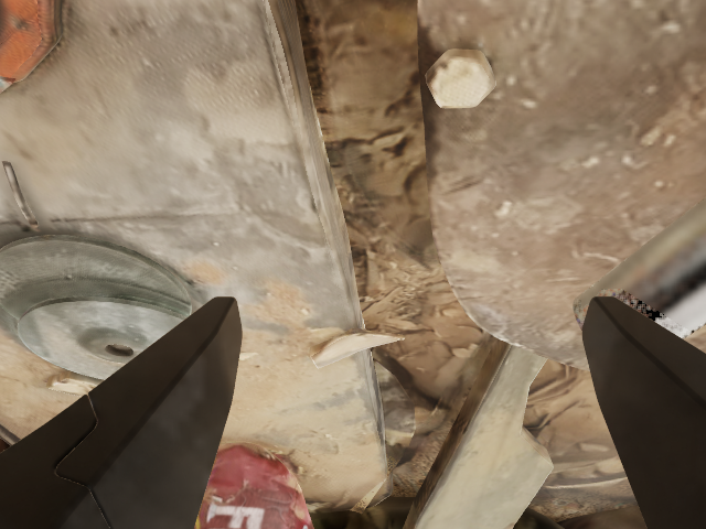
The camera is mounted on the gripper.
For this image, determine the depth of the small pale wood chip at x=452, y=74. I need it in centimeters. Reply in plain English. Close to 18.6 centimeters.
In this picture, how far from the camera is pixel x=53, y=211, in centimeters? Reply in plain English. That's 37.0 centimeters.
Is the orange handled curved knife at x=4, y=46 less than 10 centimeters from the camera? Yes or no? No
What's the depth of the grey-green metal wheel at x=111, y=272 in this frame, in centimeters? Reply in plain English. 40.4 centimeters, roughly.
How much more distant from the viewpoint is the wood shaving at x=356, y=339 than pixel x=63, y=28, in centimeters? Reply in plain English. Estimated 18.7 centimeters.
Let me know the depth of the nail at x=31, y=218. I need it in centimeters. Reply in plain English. It's 37.0 centimeters away.
